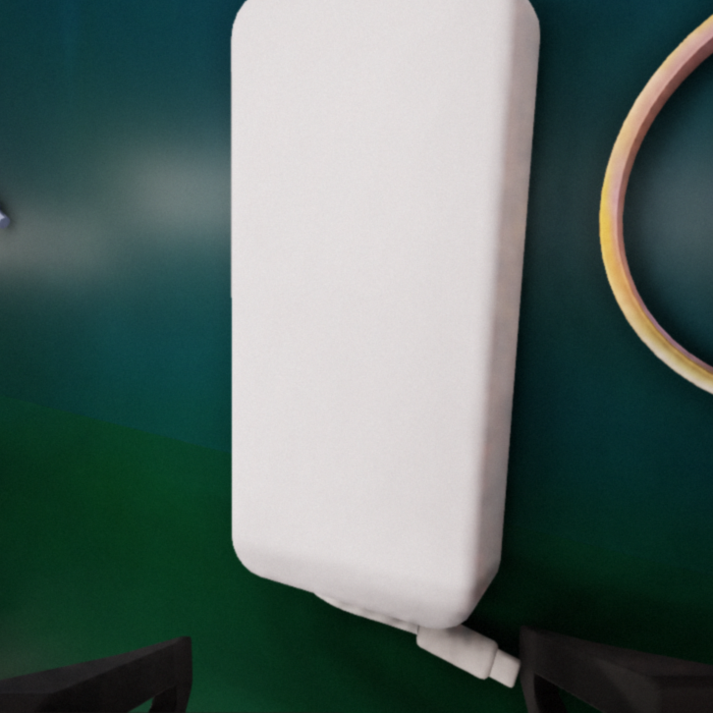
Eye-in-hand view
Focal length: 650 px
In camera coordinates, the beige tape ring at (x=680, y=57) has a depth of 13.0 cm.
The estimated depth of the white power bank at (x=370, y=301) from the camera is 14.9 cm.
The camera's distance to point (x=635, y=328) comes out to 14.0 cm.
Checking point (x=116, y=330) against point (x=618, y=695), the one with less depth is point (x=618, y=695).
